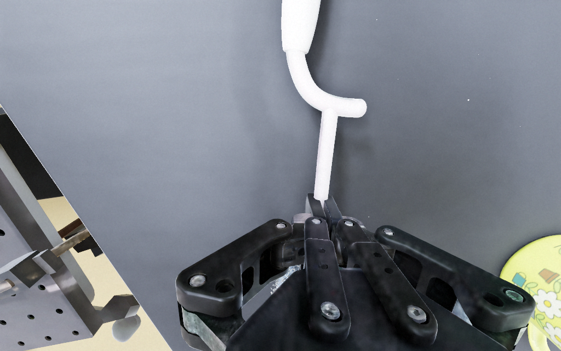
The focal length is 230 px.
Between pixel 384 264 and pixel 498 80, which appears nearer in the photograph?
pixel 384 264

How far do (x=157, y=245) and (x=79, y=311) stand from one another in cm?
11.8

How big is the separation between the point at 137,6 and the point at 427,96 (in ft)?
0.659

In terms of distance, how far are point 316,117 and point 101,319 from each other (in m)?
0.303

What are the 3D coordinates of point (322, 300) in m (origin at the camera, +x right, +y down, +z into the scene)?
(0.013, 0.038, 0.071)

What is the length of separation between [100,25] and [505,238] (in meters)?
0.357

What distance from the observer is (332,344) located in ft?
0.212

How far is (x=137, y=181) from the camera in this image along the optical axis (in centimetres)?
18.4

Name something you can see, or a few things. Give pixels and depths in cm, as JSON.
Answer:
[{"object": "scrubber brush", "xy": [293, 14], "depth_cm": 12.6}]

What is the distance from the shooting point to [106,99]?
0.536 ft

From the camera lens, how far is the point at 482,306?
0.078 m

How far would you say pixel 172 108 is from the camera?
6.55 inches

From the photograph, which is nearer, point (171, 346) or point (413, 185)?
point (413, 185)

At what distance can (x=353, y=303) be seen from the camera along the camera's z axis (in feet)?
0.256

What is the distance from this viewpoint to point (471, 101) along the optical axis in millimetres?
170

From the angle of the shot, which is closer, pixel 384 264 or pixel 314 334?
pixel 314 334

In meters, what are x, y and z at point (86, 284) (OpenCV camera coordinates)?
(-0.219, 0.123, 0.265)

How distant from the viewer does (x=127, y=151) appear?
6.93 inches
